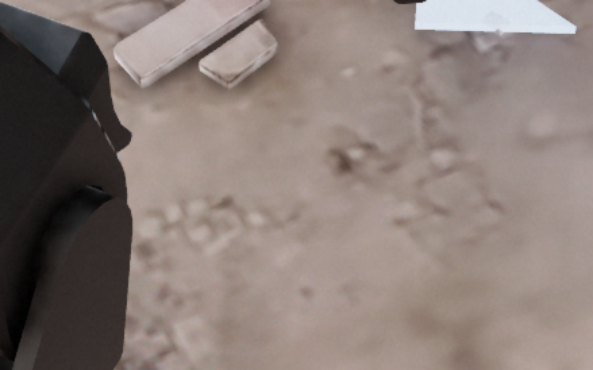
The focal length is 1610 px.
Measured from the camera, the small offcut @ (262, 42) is 576 mm away.
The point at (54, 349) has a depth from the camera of 377 mm.
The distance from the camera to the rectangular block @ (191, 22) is 582 mm.
